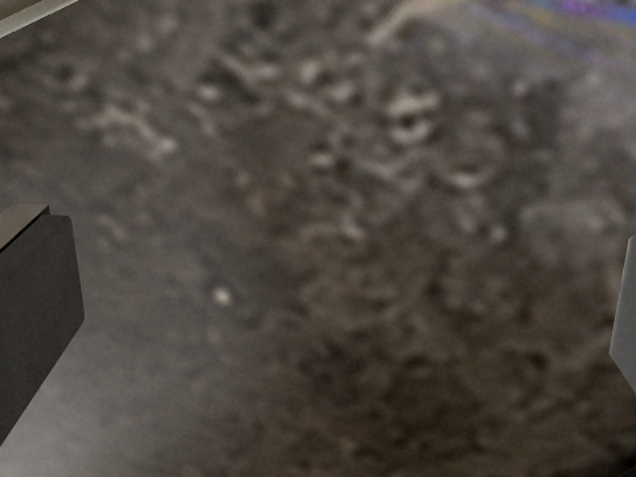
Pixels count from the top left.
Point (x=25, y=19) lies roughly three inches from the fingertips.
The gripper-frame vertical offset from the gripper line to point (x=15, y=25) comes out to one inch up.
Seen from the wrist camera, point (x=15, y=25) is offset from the fingertips by two inches left.
